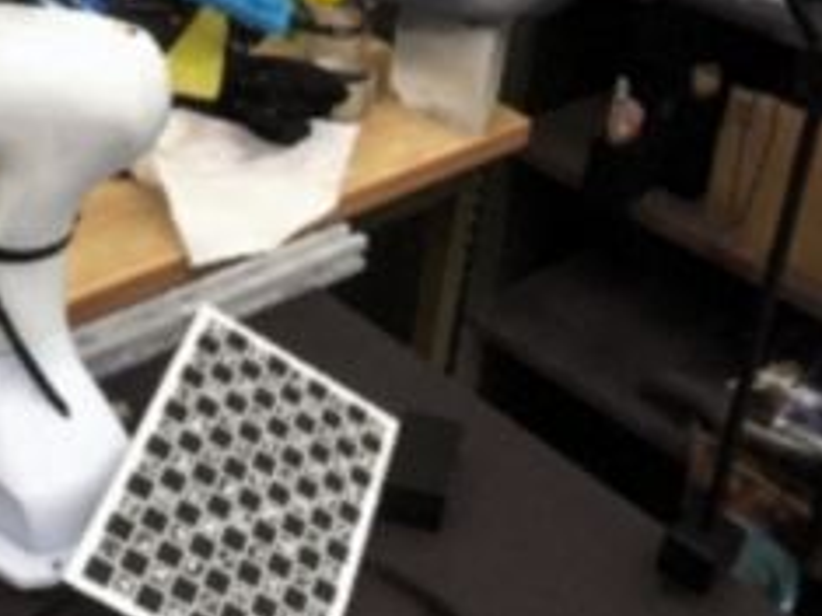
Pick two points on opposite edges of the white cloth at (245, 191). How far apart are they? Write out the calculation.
Real size: about 20.8 cm
Edge pixels: (147, 184), (335, 198)
Apparent size = sqrt((335 - 147)^2 + (198 - 184)^2) = 189 px
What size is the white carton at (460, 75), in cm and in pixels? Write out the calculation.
Real size: about 14.9 cm
Edge pixels: (391, 62), (499, 83)
Apparent size = sqrt((499 - 391)^2 + (83 - 62)^2) = 110 px
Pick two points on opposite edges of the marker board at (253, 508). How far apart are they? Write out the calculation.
Real size: about 19.9 cm
Edge pixels: (129, 444), (356, 561)
Apparent size = sqrt((356 - 129)^2 + (561 - 444)^2) = 255 px
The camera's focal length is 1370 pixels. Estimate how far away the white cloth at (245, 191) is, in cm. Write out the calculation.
Distance from the camera = focal length * real size / apparent size = 1370 * 20.8 / 189 = 150.8 cm
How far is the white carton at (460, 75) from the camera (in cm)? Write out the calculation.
Distance from the camera = focal length * real size / apparent size = 1370 * 14.9 / 110 = 185.6 cm
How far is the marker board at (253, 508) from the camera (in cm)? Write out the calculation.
Distance from the camera = focal length * real size / apparent size = 1370 * 19.9 / 255 = 106.9 cm
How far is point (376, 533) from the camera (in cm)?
114.0
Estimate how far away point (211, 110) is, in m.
1.656
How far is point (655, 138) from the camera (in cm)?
221.7
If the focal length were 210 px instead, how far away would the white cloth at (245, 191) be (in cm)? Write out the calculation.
Distance from the camera = focal length * real size / apparent size = 210 * 20.8 / 189 = 23.1 cm
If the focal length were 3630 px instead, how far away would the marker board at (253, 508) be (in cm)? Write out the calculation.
Distance from the camera = focal length * real size / apparent size = 3630 * 19.9 / 255 = 283.3 cm
